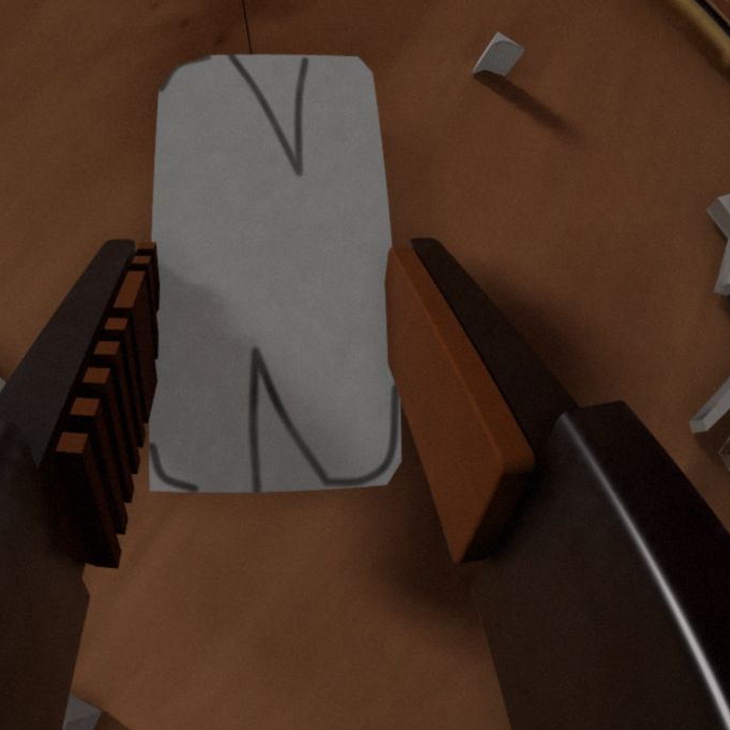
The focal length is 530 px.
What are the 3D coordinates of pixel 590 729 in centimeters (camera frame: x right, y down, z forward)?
(1.6, 2.5, 2.9)

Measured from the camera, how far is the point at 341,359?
2.76 inches

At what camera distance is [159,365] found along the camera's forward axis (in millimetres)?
65

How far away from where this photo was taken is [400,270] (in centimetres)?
6.4

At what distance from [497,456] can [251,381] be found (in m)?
0.04

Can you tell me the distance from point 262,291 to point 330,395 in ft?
0.05

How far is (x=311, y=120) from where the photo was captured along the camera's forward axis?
0.07 meters

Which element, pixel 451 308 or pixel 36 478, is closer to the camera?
pixel 36 478

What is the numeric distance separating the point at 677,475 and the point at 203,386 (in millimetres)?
54

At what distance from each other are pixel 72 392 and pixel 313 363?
0.113 ft

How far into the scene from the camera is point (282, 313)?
68mm

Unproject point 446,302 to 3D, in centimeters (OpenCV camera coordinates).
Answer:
(0.9, -0.6, 5.8)

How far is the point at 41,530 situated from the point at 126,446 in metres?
0.02

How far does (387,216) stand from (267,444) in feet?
0.11

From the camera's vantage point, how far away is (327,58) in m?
0.07

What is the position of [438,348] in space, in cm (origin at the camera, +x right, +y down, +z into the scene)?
(0.7, -0.1, 5.2)

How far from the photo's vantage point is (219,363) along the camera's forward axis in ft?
0.22

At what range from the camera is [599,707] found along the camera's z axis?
28mm

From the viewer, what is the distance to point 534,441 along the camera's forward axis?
4.1 centimetres
